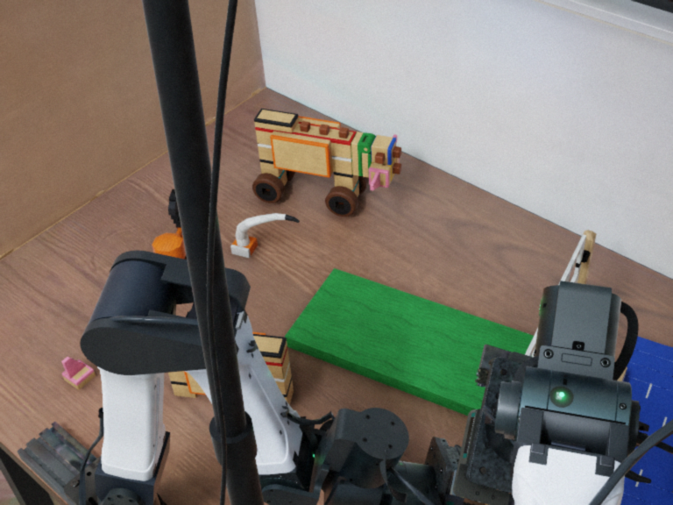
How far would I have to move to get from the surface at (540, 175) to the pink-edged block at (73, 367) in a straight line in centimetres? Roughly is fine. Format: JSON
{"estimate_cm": 75}
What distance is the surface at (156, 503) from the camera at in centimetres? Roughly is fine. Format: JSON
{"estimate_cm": 102}
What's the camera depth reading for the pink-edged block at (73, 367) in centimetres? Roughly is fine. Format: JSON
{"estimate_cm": 123}
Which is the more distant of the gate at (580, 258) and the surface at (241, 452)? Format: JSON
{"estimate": "gate at (580, 258)"}
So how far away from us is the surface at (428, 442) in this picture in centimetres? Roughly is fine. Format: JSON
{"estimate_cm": 115}
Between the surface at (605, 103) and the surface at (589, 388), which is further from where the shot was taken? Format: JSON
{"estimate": "surface at (605, 103)"}
